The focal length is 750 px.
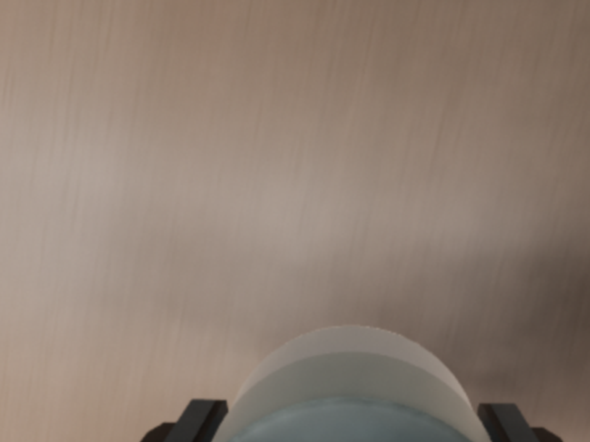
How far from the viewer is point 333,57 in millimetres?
201

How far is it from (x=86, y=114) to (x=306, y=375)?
0.390 ft

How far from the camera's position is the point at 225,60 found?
203mm

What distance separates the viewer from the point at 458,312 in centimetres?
20.7

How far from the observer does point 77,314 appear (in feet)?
0.707

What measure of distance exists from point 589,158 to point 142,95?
0.402 feet

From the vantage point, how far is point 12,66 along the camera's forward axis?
0.208 m

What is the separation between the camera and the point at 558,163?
0.655 feet

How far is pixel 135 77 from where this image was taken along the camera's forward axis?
20.5cm

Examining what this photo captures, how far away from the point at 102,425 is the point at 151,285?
45 millimetres

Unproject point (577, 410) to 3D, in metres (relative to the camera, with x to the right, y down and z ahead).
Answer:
(0.080, 0.054, 0.208)

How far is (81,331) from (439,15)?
13.3 centimetres

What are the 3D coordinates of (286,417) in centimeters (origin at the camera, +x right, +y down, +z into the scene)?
(-0.1, 2.8, 10.7)

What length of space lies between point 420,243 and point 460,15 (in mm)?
62

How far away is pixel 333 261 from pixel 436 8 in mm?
73

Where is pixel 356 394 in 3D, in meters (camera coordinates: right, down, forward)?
(0.009, 0.025, 0.108)

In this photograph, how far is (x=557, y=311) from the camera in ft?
0.672

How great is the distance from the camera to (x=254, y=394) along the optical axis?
124 mm
